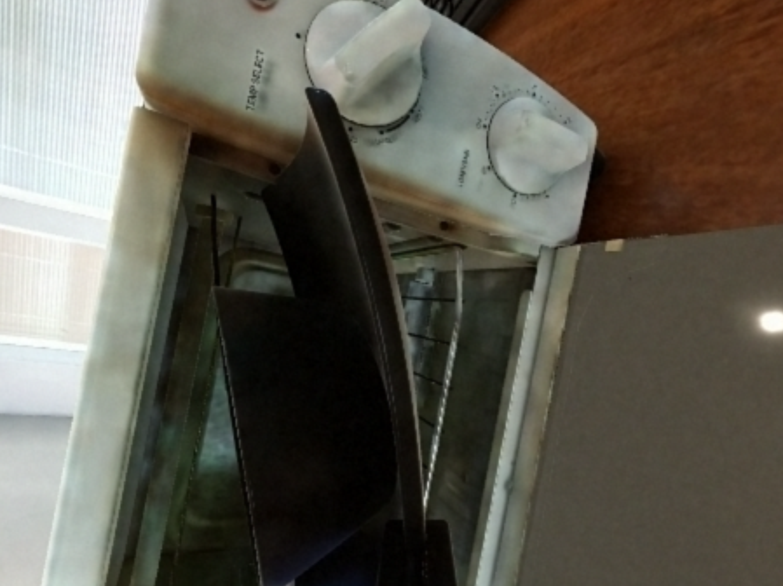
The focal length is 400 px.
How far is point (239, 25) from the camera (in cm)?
12.0
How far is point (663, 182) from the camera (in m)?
0.183
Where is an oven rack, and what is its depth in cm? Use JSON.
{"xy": [459, 278], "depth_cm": 18.3}
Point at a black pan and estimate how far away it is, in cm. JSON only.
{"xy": [313, 464], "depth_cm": 9.3}
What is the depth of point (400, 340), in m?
0.086
